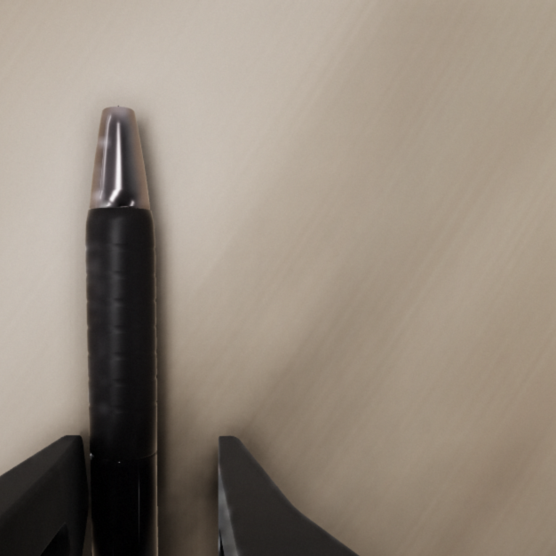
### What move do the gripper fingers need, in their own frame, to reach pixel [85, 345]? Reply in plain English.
Roughly 1.1 cm to the left, 1.7 cm up and 1.1 cm forward.

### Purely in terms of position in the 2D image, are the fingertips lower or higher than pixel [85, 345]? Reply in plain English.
In the 2D image, the fingertips appear lower than pixel [85, 345].

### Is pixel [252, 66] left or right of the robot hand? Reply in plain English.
Right, I think.

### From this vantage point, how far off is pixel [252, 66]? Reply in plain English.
Looks like 10.8 cm.

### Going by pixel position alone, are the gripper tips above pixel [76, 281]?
No.

